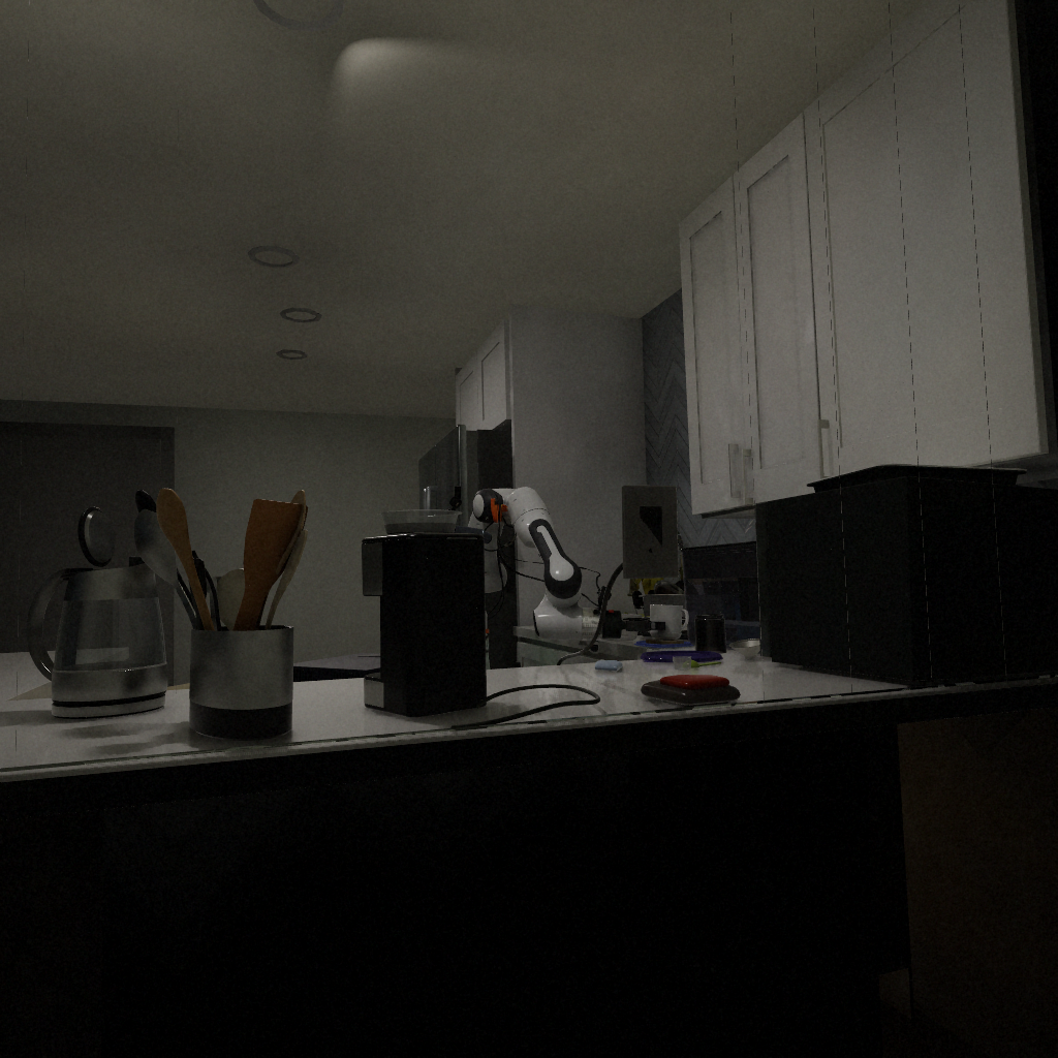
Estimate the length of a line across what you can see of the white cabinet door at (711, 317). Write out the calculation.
Real span ~ 92.2 cm
Opposite edges: (705, 199), (721, 511)
Apparent span = sqrt((721 - 705)**2 + (511 - 199)**2) = 312 px
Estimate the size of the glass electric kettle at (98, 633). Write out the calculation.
Real span ~ 22.3 cm
Opposite edges: (26, 644), (162, 624)
Apparent span = sqrt((162 - 26)**2 + (644 - 624)**2) = 137 px
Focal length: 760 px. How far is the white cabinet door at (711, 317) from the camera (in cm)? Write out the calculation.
Distance = focal length * real span / apparent span = 760 * 92.2 / 312 = 224.6 cm
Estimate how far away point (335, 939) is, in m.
0.863
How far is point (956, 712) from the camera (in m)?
1.114
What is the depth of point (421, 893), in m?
0.896
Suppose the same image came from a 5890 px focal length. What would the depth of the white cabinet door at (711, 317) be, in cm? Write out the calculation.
Distance = focal length * real span / apparent span = 5890 * 92.2 / 312 = 1740.6 cm
